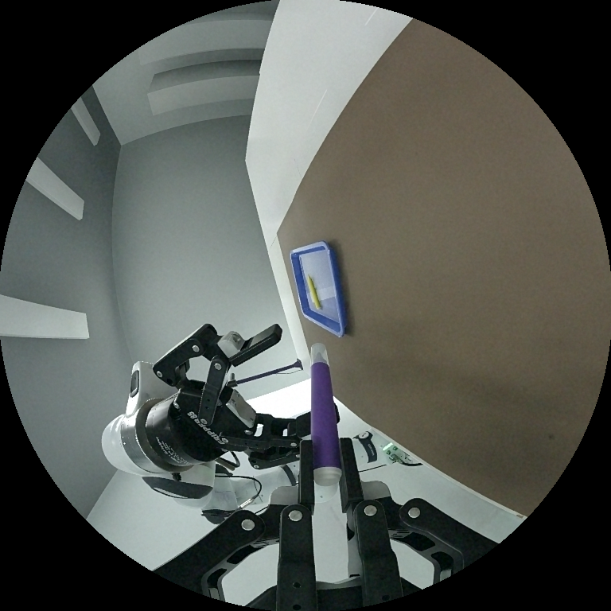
So how far away from us is the purple pen seen at [328, 470] in this picture? Reply in plain English.
=> From the viewpoint of this photo, the purple pen seen at [328, 470] is 7.7 centimetres away.
Check which of the point at [456, 282] and the blue tray seen at [306, 258] is farther from the camera. Reply in plain English.
=> Given the point at [456, 282] and the blue tray seen at [306, 258], the farther one from the lens is the blue tray seen at [306, 258].
What's the camera depth reading for the point at [497, 433]? Reply in plain English.
=> From where the picture was taken, the point at [497, 433] is about 18.0 centimetres away.
What's the depth to the point at [501, 186]? Reply in plain English.
=> From the viewpoint of this photo, the point at [501, 186] is 13.0 centimetres away.
Which is closest to the camera between the point at [393, 89] and the point at [178, 500]? Reply in plain English.
=> Of the point at [178, 500] and the point at [393, 89], the one nearer the lens is the point at [393, 89].
Find the distance between the point at [469, 278] and the camera. Reply in plain English.
=> Measured from the camera, the point at [469, 278] is 21.3 centimetres away.
Distance of the point at [359, 114] from the lens? Reply in plain English.
=> The camera's distance to the point at [359, 114] comes out to 26.9 centimetres.
Measure the straight-line distance from the purple pen seen at [328, 470] to the blue tray seen at [306, 258]. Reply in plain English.
=> The purple pen seen at [328, 470] and the blue tray seen at [306, 258] are 68.5 centimetres apart.
